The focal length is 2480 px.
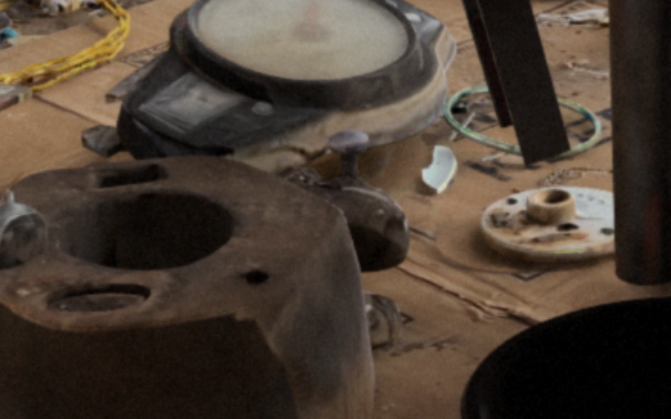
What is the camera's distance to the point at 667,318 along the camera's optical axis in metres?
0.787

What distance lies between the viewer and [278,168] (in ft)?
3.575

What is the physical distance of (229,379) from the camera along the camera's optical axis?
0.887 m

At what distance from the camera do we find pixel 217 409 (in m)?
0.890

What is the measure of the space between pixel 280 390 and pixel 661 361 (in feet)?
0.530

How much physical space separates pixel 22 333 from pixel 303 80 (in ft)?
0.852

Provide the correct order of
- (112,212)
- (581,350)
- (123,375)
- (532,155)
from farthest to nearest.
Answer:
(532,155)
(112,212)
(123,375)
(581,350)

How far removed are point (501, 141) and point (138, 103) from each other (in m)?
0.179

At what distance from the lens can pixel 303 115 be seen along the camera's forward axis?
110.5 cm

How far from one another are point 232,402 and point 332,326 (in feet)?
0.162

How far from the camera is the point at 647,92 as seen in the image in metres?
0.729

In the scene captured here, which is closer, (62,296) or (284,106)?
(62,296)

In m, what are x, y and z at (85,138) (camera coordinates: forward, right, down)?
(1.120, -0.113, -0.032)

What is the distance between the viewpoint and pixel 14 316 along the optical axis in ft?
2.937

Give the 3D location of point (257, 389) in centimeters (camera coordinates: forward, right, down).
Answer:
(89.1, -2.8, 6.4)

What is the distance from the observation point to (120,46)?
1.343 metres

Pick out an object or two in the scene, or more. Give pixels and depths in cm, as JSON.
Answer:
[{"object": "white round disc", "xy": [541, 232], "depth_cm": 107.6}, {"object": "motor housing", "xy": [218, 304], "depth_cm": 88.1}]
